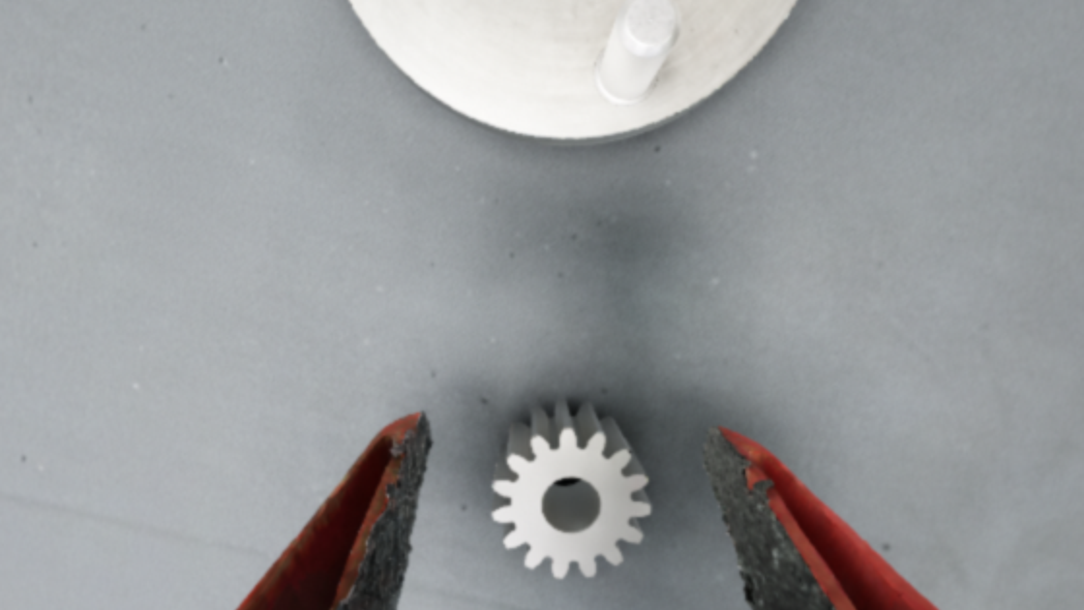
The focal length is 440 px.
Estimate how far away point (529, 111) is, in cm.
12.0
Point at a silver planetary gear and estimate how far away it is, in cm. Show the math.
Pixel: (529, 519)
Edge pixels: (494, 488), (642, 488)
Span in pixels = 642 - 494 = 148 px
True span ≈ 3.9 cm
Depth = focal length × true span / span in pixels = 440 × 3.9 / 148 = 11.6 cm
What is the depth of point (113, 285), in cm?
13.7
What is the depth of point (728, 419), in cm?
13.7
